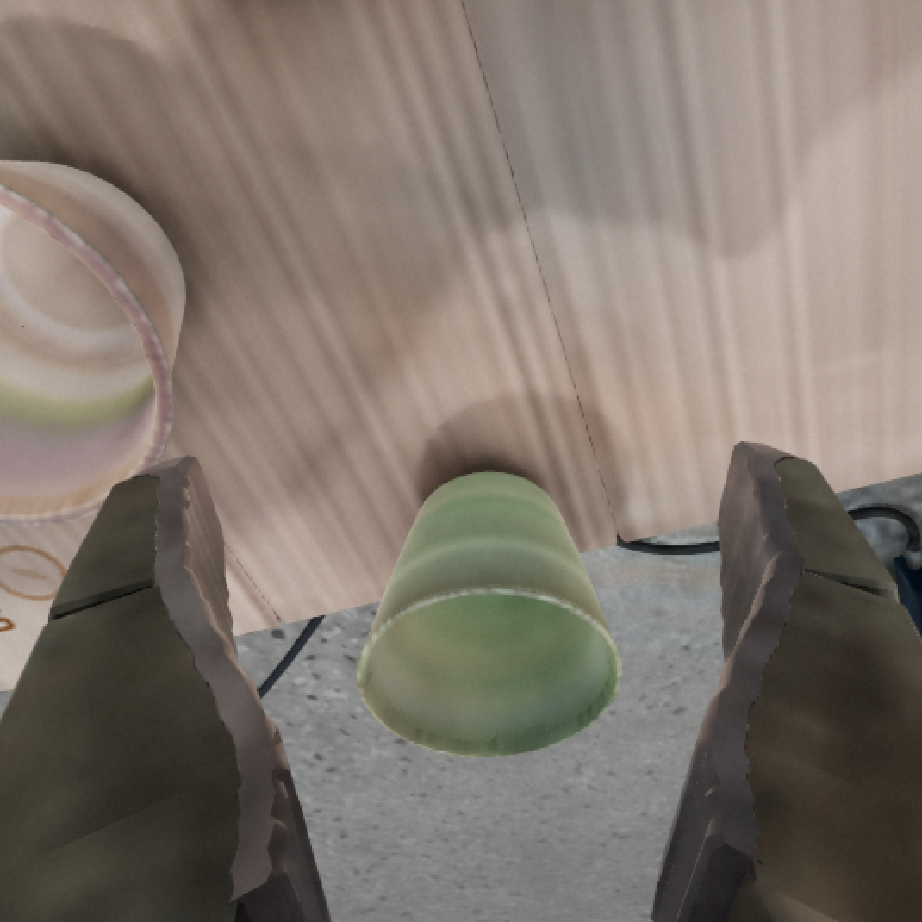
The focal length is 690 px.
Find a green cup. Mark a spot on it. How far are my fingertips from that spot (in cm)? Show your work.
Where the fingertips would meet: pixel (482, 469), depth: about 14.5 cm
Green cup: pixel (486, 578), depth: about 19.1 cm
Forward = object depth - fingertip depth = 19.1 - 14.5 = 4.6 cm
Right of the fingertips: about -0.1 cm
Down from the fingertips: about 3.6 cm
Straight-line distance = sqrt(forward^2 + right^2 + down^2) = sqrt(4.6^2 + (-0.1)^2 + 3.6^2) = 5.8 cm
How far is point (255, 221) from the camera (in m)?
0.20
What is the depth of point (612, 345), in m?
0.23
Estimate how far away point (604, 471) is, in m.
0.26
